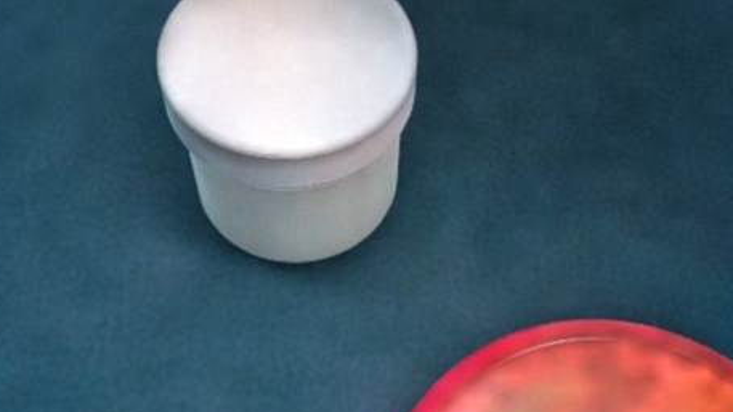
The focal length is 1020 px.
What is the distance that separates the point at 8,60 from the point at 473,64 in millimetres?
120

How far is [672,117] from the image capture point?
26.1 cm

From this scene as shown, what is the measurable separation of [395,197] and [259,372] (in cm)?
5.4

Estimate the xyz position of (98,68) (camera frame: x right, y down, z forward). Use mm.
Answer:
(-69, -36, 267)

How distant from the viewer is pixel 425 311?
23.1cm

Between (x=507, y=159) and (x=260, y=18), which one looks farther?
(x=507, y=159)

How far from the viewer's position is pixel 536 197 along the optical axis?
247 millimetres

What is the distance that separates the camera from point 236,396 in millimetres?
220

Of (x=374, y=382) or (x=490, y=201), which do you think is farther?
(x=490, y=201)

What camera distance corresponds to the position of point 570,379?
215 millimetres

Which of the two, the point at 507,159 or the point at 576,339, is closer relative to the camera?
the point at 576,339

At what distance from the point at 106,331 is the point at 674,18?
170mm

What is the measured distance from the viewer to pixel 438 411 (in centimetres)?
21.1

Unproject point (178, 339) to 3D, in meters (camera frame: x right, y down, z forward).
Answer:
(-0.041, 0.029, 0.227)

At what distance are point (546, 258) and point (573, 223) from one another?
0.012 m

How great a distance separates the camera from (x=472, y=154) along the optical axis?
0.833 ft

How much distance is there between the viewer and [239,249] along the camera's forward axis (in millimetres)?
239
